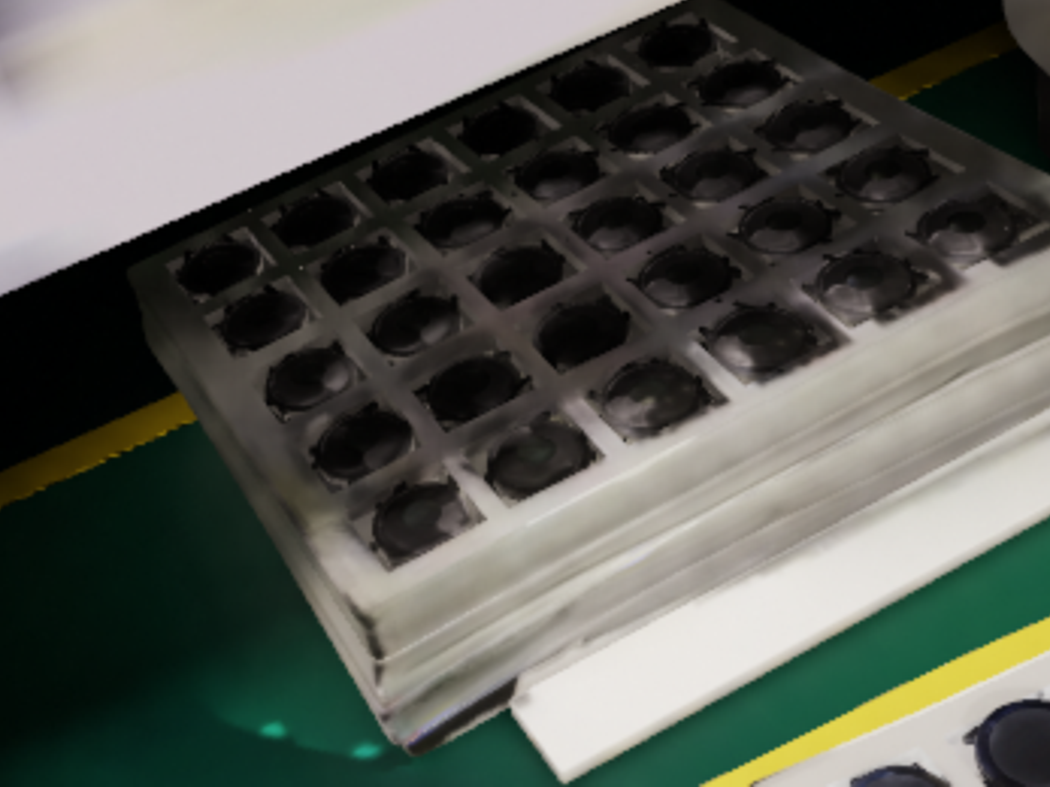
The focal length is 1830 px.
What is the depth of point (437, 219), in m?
1.06
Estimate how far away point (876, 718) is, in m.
0.85
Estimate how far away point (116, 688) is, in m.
0.98
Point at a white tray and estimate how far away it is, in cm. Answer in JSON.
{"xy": [915, 740], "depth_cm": 77.1}
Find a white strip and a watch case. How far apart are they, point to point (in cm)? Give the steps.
White strip: at (1009, 470), depth: about 93.3 cm
Watch case: at (646, 410), depth: about 89.3 cm
Difference in the image plane: about 19.6 cm
Depth difference = 93.3 - 89.3 = 4.0 cm
Total distance = sqrt(difference in the image plane^2 + depth difference^2) = sqrt(19.6^2 + 4.0^2) = 20.0 cm
